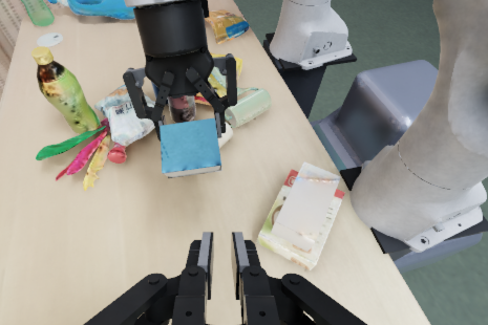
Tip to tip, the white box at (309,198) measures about 13 cm.
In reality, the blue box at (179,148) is 7 cm wide.
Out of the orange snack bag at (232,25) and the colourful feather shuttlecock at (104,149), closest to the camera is the colourful feather shuttlecock.
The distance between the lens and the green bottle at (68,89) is 52 cm.
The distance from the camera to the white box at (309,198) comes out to 43 cm.
